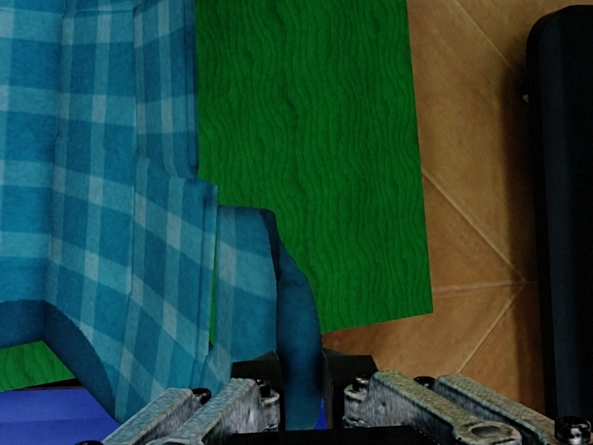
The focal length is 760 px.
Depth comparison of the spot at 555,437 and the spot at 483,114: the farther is the spot at 483,114.
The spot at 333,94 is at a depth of 57.8 cm.
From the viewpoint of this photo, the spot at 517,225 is 75.3 cm away.
